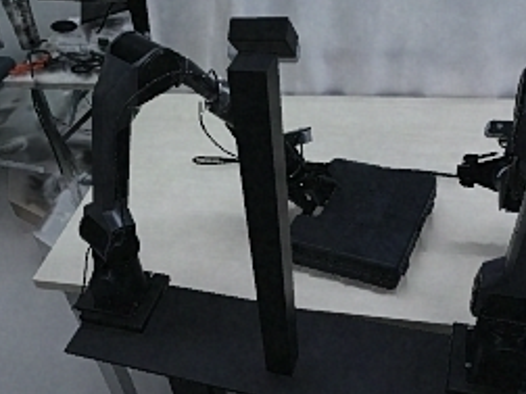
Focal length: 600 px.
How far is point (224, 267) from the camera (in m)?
1.110
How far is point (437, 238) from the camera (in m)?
1.097
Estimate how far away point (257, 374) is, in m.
0.912
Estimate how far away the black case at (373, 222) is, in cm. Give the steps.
True size ~ 21.6 cm
Edges: (307, 204), (419, 235)
Size in the image = sqrt((419 - 307)**2 + (235 - 204)**2) = 116 px
Depth = focal length * true size / size in the image = 600 * 21.6 / 116 = 111.7 cm
